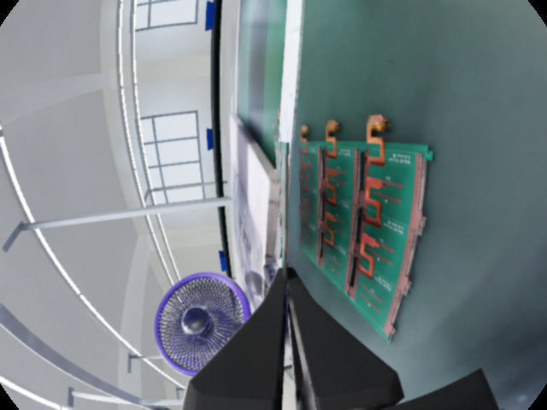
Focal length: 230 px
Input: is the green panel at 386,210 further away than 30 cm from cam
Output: no
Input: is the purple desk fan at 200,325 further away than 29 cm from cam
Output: no
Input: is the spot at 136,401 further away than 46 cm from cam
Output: yes
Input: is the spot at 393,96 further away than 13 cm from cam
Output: no
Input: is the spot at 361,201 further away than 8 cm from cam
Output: yes
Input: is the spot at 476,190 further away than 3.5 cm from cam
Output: yes
